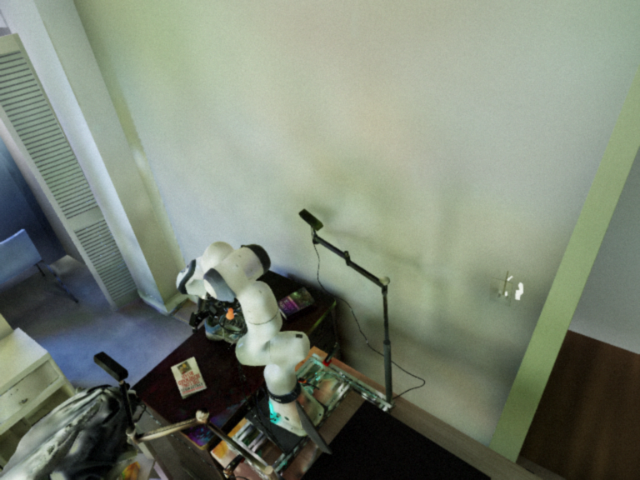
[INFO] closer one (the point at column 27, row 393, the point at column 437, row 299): the point at column 437, row 299
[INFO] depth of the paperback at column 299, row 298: 2.1 m
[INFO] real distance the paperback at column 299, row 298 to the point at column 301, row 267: 0.2 m
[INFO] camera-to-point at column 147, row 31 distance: 2.0 m
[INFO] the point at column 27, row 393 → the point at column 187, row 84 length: 1.8 m
